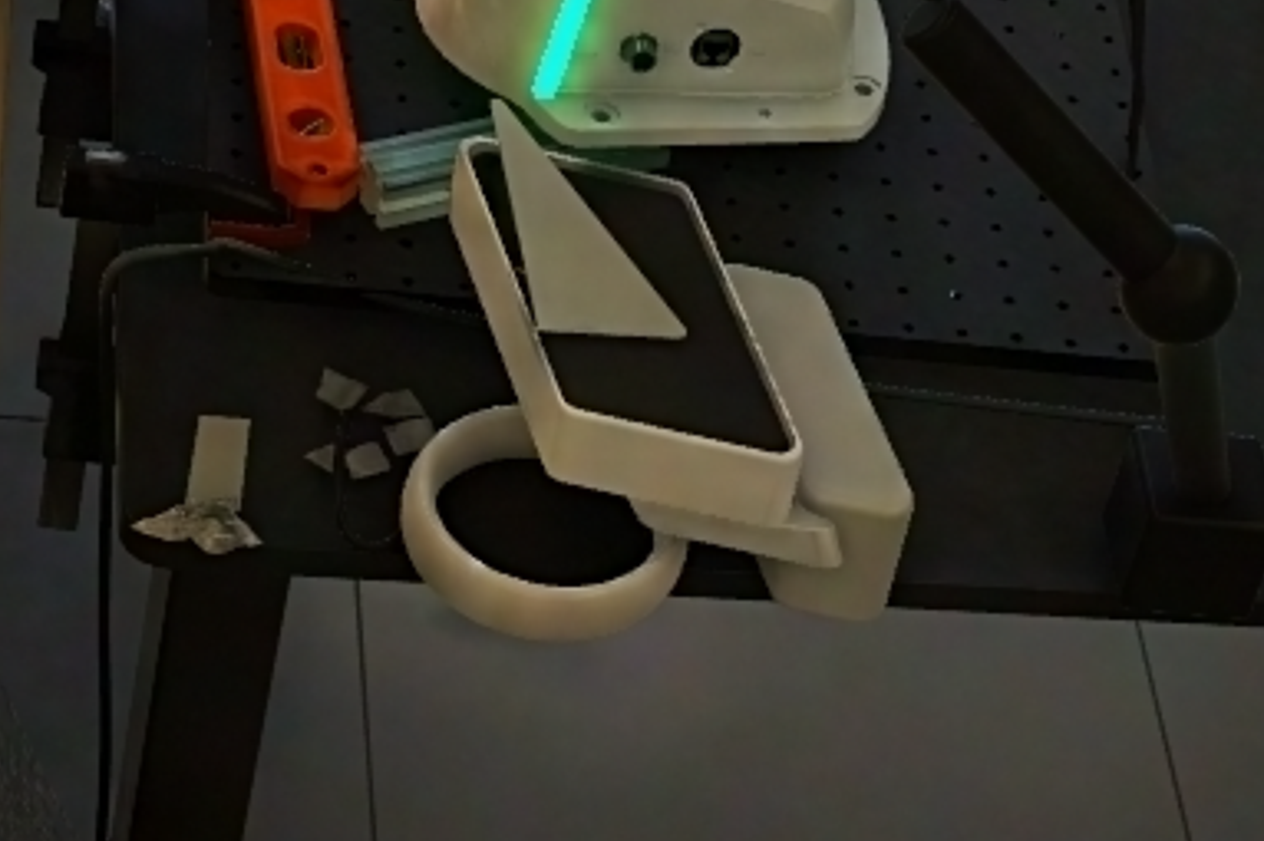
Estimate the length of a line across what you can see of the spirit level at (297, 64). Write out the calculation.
Real size ≈ 4.0 cm
Opposite edges: (254, 72), (339, 58)
Size in the image = √((339 - 254)² + (72 - 58)²) = 86 px
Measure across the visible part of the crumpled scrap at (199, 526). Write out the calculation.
Real size ≈ 4.7 cm
Opposite edges: (132, 526), (246, 526)
Size in the image = 246 - 132 = 114 px
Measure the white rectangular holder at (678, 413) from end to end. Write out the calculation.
Real size ≈ 22.7 cm
Opposite edges: (459, 241), (913, 495)
Size in the image = √((913 - 459)² + (495 - 241)²) = 520 px
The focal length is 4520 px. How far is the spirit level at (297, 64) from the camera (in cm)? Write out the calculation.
Distance from the camera = focal length × real size / size in the image = 4520 × 4.0 / 86 = 210.2 cm
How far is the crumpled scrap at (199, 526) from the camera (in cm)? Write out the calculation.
Distance from the camera = focal length × real size / size in the image = 4520 × 4.7 / 114 = 186.4 cm
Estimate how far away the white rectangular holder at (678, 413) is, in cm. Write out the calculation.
Distance from the camera = focal length × real size / size in the image = 4520 × 22.7 / 520 = 197.3 cm
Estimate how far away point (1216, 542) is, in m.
1.923
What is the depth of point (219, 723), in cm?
231.8
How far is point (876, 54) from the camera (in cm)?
213.3
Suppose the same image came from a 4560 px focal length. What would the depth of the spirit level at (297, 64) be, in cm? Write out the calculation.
Distance from the camera = focal length × real size / size in the image = 4560 × 4.0 / 86 = 212.1 cm
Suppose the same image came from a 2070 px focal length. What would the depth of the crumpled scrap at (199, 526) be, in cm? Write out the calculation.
Distance from the camera = focal length × real size / size in the image = 2070 × 4.7 / 114 = 85.3 cm
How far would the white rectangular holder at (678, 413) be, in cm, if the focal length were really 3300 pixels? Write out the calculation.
Distance from the camera = focal length × real size / size in the image = 3300 × 22.7 / 520 = 144.1 cm
